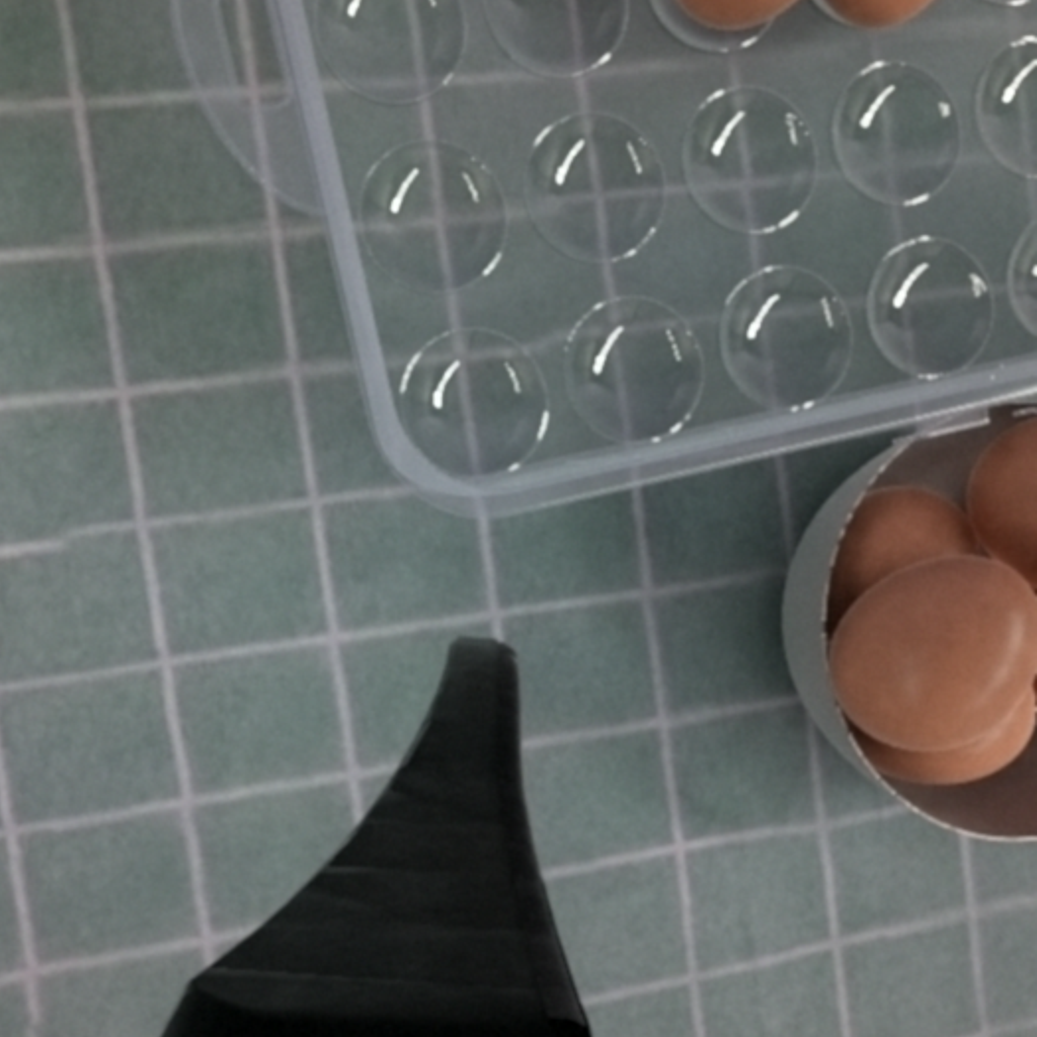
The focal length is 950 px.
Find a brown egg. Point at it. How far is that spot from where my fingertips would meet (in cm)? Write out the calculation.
Where the fingertips would meet: at (797, 694), depth ≈ 11.8 cm
Brown egg: at (964, 617), depth ≈ 21.7 cm
Ahead = object depth − fingertip depth = 21.7 − 11.8 = 9.9 cm
Right of the fingertips ≈ 7.9 cm
Down from the fingertips ≈ -0.8 cm
Total distance = √(ahead² + right² + down²) = √(9.9² + 7.9² + (-0.8)²) = 12.7 cm
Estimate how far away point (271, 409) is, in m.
0.266
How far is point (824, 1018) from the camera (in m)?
0.297
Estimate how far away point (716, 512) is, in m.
0.287
